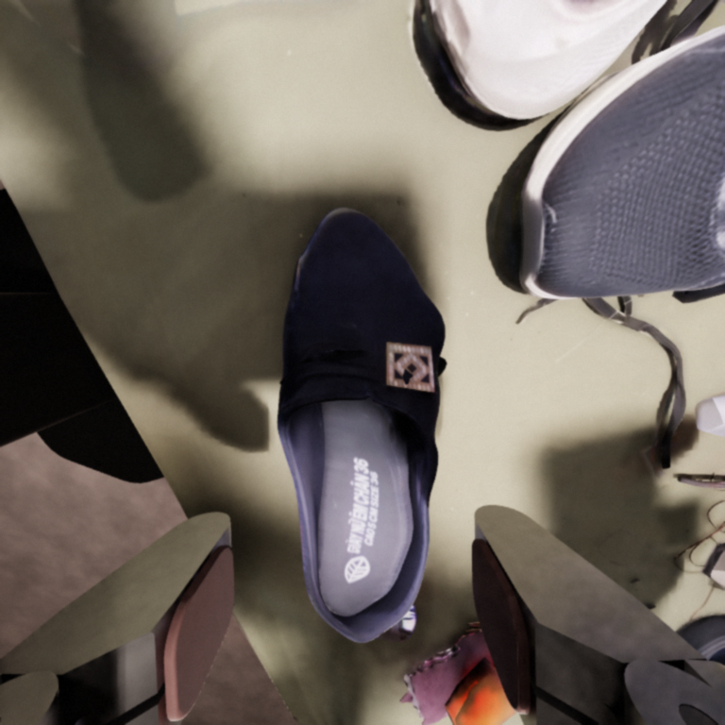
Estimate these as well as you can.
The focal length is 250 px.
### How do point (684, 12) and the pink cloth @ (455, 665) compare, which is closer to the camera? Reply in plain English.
Closer: point (684, 12)

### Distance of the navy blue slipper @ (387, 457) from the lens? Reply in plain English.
Looks like 145 millimeters.

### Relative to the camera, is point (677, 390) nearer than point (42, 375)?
Yes

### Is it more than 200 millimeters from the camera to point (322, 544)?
No

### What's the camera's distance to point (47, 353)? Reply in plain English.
264 millimeters from the camera.

